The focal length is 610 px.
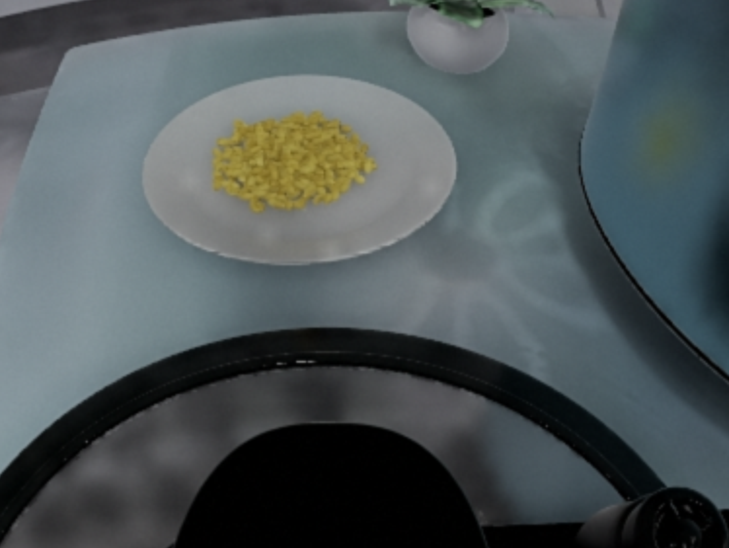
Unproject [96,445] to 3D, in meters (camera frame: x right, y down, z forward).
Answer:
(-0.076, 0.048, 0.155)

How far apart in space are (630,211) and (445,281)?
8.3 cm

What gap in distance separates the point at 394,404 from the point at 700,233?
0.119m

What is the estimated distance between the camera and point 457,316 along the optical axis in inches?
9.55

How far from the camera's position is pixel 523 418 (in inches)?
6.65

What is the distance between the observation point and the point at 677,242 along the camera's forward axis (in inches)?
7.67

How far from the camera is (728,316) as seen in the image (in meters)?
0.183

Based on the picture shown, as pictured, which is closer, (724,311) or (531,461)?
(531,461)

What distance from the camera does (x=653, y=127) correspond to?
7.69 inches

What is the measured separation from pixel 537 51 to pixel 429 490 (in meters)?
0.395

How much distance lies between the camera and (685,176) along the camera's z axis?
184 mm

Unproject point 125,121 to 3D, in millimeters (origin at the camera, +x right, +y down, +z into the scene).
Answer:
(-140, -93, 334)

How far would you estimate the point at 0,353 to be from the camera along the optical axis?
219mm

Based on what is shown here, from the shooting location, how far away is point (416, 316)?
9.51 inches

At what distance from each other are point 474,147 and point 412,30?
4.08 inches

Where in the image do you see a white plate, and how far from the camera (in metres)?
(184,184), 0.279 metres

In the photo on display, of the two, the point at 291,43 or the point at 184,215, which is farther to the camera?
the point at 291,43

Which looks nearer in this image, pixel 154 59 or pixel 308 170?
pixel 308 170
